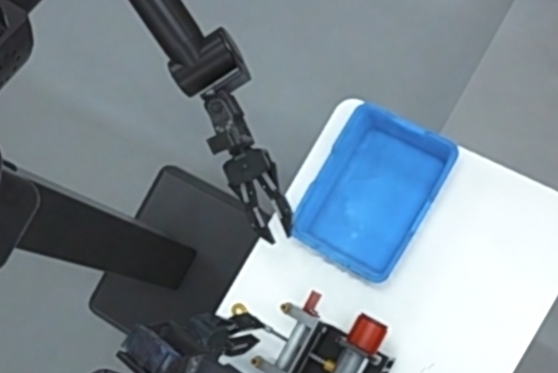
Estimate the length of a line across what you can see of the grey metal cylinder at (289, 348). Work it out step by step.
Physical size ≈ 9.1 cm
Edges: (279, 368), (303, 324)
Size in pixels = sqrt((303 - 279)^2 + (368 - 324)^2) = 50 px
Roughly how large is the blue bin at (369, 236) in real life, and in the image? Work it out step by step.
Physical size ≈ 32.2 cm
Edges: (332, 260), (411, 123)
Size in pixels = sqrt((411 - 332)^2 + (260 - 123)^2) = 158 px
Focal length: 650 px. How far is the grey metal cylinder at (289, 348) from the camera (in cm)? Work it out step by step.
Distance from the camera = focal length * physical size / size in pixels = 650 * 9.1 / 50 = 118.3 cm
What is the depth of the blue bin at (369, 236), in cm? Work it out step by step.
Distance from the camera = focal length * physical size / size in pixels = 650 * 32.2 / 158 = 132.5 cm
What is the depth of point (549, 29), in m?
2.09
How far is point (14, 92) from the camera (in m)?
2.68
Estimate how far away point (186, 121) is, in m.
2.42
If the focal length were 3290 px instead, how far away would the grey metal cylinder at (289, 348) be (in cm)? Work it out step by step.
Distance from the camera = focal length * physical size / size in pixels = 3290 * 9.1 / 50 = 598.8 cm
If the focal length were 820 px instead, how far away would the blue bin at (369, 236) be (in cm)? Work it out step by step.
Distance from the camera = focal length * physical size / size in pixels = 820 * 32.2 / 158 = 167.1 cm
